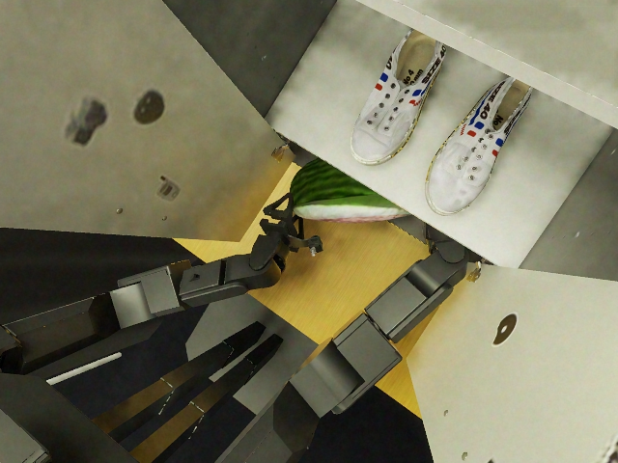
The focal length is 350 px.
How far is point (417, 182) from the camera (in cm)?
61.5
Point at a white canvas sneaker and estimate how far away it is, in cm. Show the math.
Location: (457, 178)
Endpoints: (452, 133), (497, 157)
Size in the image = √((497 - 452)² + (157 - 133)²) = 51 px
Real size ≈ 8.2 cm
Distance = focal length × real size / size in the image = 350 × 8.2 / 51 = 56.3 cm
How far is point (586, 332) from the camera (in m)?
0.30
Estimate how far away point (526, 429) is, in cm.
29.4
